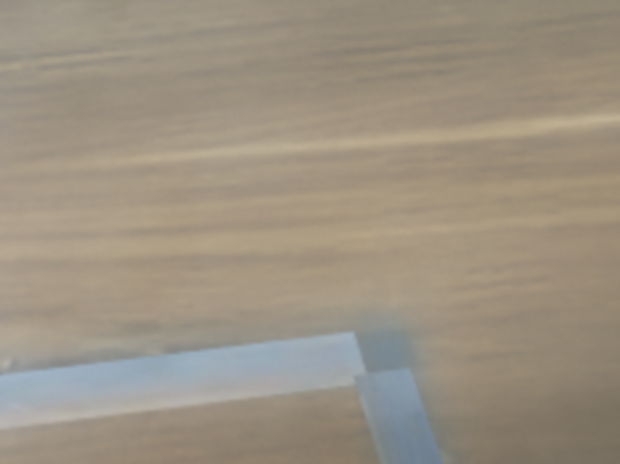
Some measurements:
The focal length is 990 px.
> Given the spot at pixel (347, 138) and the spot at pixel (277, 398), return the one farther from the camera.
spot at pixel (347, 138)
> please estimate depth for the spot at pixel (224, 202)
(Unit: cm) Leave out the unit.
34.5
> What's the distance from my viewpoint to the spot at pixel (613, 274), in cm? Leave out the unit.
35.9
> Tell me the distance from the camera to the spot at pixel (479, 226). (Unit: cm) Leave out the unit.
36.0
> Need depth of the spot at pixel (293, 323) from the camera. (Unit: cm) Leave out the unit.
32.4
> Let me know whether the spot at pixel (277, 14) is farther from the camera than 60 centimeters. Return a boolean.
false
